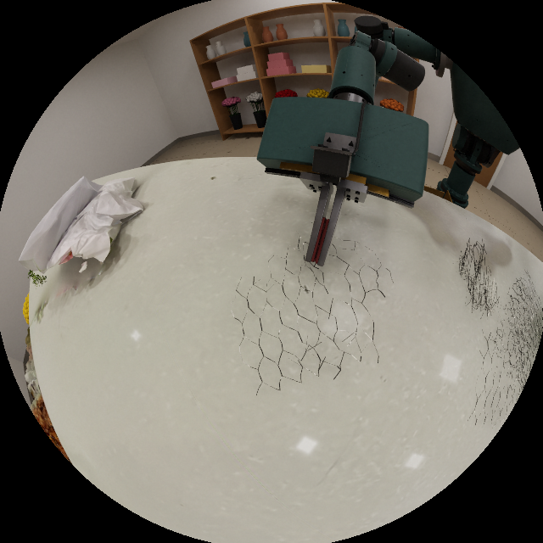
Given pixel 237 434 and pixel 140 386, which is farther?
pixel 140 386

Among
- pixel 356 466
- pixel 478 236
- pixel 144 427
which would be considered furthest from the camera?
pixel 478 236

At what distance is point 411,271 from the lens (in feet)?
0.55

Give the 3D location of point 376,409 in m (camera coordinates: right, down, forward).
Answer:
(0.086, 0.114, 0.112)

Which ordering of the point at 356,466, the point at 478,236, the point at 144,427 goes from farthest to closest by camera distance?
the point at 478,236 → the point at 144,427 → the point at 356,466

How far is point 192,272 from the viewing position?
21.2 cm

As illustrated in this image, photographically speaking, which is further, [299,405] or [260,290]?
[260,290]

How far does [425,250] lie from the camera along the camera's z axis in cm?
17.6

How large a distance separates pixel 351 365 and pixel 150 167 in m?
0.70

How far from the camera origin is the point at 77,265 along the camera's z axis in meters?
0.29

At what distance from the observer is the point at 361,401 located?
0.12 meters

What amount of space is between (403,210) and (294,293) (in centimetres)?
19.3

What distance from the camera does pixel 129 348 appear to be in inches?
6.82

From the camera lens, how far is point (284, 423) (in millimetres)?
121

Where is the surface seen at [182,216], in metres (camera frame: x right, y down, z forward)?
(-0.141, -0.087, 0.273)

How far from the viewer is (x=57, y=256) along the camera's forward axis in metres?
0.18

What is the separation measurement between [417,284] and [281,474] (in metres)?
0.22

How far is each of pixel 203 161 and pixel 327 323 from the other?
0.43 m

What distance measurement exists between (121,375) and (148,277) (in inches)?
5.29

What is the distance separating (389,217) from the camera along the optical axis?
208mm

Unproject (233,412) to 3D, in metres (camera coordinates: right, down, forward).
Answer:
(-0.032, 0.121, 0.131)

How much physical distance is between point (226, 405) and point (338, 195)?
0.20 metres
